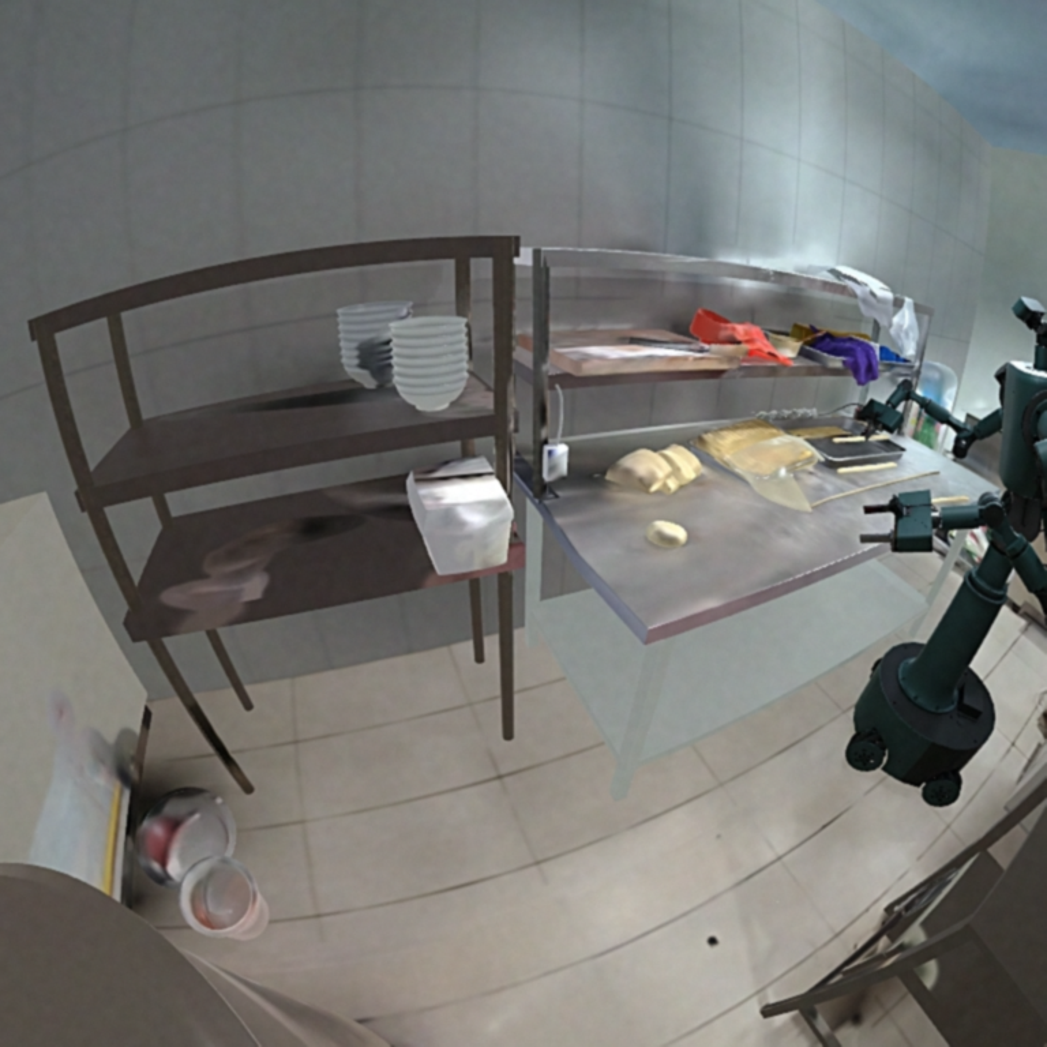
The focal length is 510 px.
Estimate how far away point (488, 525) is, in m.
0.96
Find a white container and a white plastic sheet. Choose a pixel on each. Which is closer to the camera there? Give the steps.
White container: at (481, 518), depth ~ 94.9 cm
White plastic sheet: at (875, 303), depth ~ 129.8 cm
Comparison: 94.9 < 129.8
Answer: white container
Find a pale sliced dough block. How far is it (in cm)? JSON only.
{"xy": [751, 451], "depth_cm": 132.6}
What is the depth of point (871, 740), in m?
1.23
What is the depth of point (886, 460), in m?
1.50
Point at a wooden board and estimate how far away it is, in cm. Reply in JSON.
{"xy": [584, 346], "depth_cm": 117.1}
